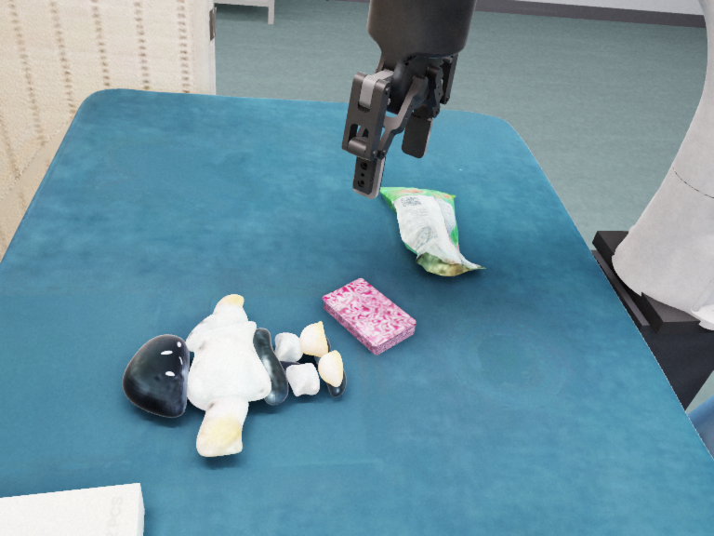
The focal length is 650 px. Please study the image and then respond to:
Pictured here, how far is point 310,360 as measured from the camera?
639mm

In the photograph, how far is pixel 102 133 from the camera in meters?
0.925

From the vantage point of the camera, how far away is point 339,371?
1.905 feet

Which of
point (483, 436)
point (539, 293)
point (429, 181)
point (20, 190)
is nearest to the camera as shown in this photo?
point (483, 436)

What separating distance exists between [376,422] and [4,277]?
1.369ft

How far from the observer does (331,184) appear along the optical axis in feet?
2.928

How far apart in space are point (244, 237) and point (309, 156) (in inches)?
8.59

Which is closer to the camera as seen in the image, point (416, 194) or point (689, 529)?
point (689, 529)

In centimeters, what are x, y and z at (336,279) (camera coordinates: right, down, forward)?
(-2.4, 1.3, 73.8)

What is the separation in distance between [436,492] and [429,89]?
332 millimetres

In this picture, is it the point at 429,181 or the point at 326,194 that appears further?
the point at 429,181

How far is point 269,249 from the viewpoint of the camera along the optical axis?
30.14 inches

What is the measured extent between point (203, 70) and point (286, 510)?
765 mm

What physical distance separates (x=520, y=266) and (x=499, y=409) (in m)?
0.236

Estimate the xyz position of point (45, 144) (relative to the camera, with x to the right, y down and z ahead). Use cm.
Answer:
(-55.4, -21.9, 114.9)

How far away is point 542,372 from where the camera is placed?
2.178ft

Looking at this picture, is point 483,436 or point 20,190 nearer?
point 483,436

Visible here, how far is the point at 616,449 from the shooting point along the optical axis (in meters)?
0.599

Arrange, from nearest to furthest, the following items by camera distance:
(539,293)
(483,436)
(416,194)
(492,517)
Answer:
(492,517)
(483,436)
(539,293)
(416,194)

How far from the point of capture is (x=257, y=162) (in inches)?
36.00

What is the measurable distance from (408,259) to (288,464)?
32.0cm

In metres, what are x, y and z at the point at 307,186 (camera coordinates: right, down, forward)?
(-0.068, -0.111, 0.881)

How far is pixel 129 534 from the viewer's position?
445 mm
